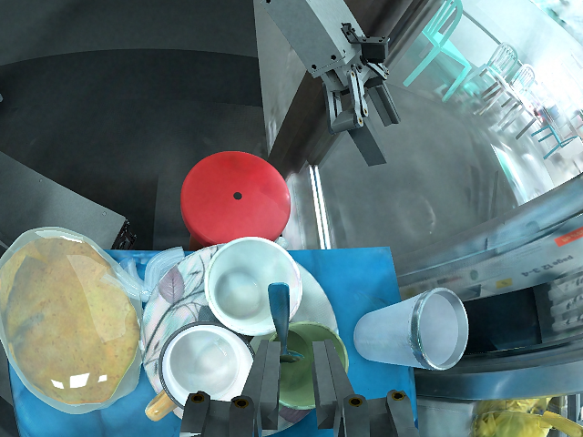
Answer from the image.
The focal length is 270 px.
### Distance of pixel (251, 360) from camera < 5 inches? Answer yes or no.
no

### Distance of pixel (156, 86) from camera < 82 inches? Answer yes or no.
yes

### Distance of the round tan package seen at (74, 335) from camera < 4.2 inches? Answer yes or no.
no

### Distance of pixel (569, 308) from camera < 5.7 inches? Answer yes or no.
no

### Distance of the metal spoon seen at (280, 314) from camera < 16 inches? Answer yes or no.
yes

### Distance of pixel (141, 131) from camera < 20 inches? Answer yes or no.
no

